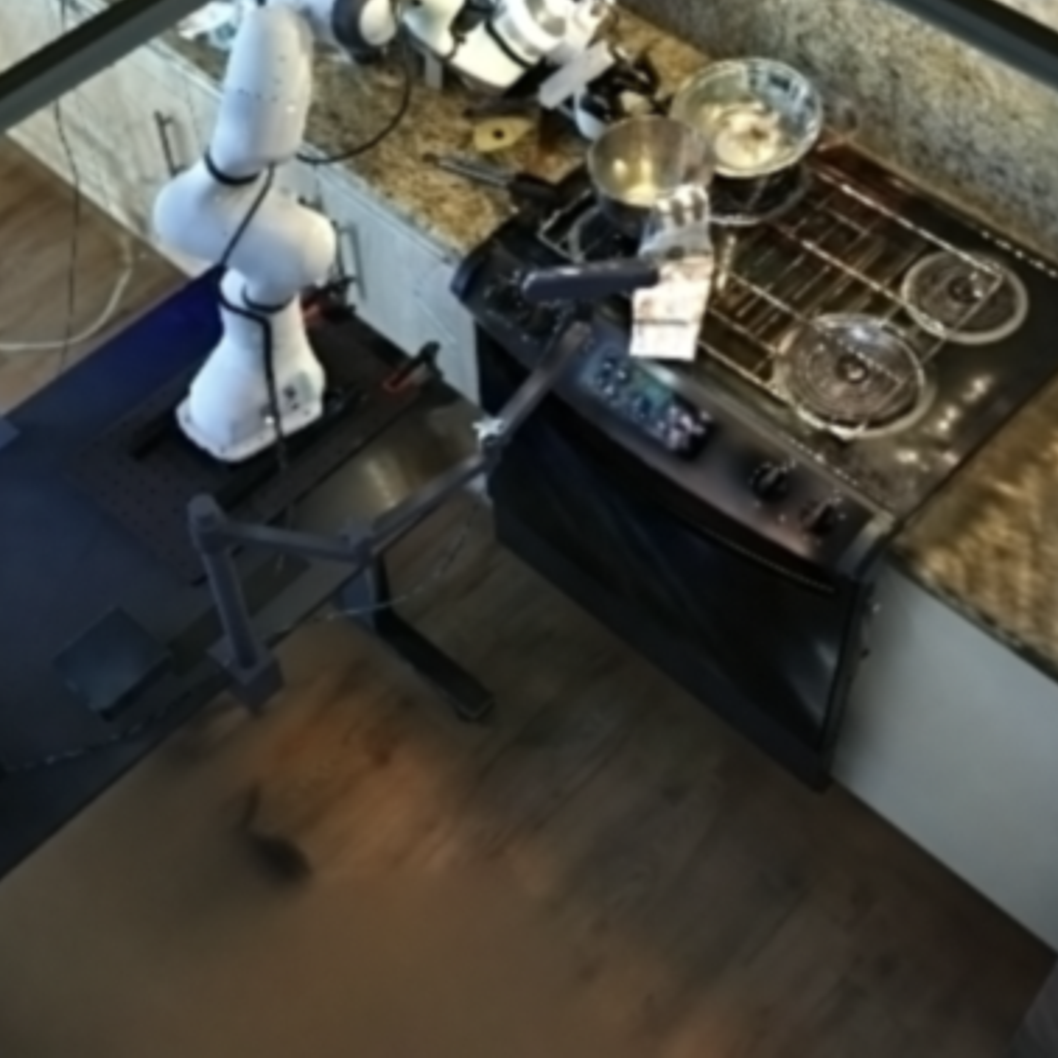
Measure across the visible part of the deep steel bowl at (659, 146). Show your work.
Real size ~ 20.4 cm
Opposite edges: (596, 201), (702, 131)
Size in the image = sqrt((702 - 596)**2 + (201 - 131)**2) = 127 px
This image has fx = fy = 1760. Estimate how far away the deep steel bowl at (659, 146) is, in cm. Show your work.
Distance = focal length * real size / size in the image = 1760 * 20.4 / 127 = 282.7 cm
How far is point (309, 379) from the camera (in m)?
2.554
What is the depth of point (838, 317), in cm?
265.5
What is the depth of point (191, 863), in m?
3.072
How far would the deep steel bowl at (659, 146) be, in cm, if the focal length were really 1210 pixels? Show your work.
Distance = focal length * real size / size in the image = 1210 * 20.4 / 127 = 194.4 cm
